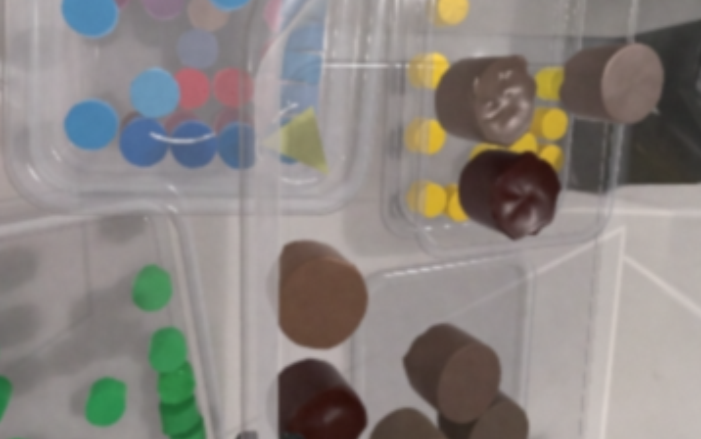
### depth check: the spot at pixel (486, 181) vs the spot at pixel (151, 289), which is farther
The spot at pixel (151, 289)

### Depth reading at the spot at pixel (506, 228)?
10.2 centimetres

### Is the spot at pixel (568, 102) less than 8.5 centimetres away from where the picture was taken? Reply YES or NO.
NO

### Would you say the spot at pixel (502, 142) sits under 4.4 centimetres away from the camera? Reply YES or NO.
NO

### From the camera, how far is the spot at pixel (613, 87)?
10.5 centimetres

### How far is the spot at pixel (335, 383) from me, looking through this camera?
9.4 centimetres

